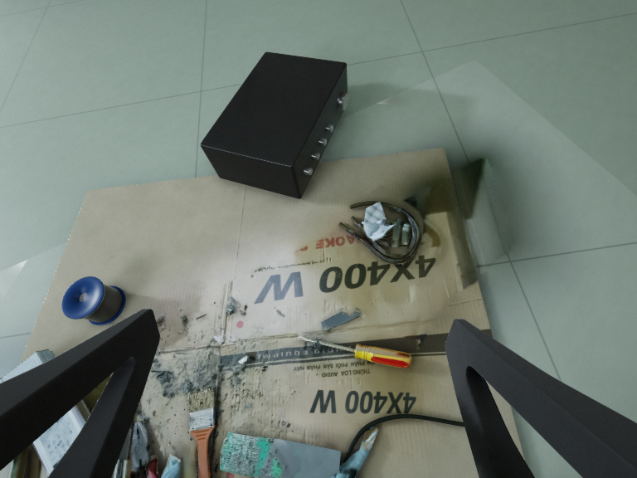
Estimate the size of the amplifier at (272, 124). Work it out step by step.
Actual size ≈ 31.4 cm
Endpoints: (244, 184), (306, 57)
Apparent size = √((306 − 244)² + (184 − 57)²) = 141 px
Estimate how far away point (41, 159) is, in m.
0.814
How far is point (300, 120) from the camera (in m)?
0.613
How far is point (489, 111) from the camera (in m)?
0.726
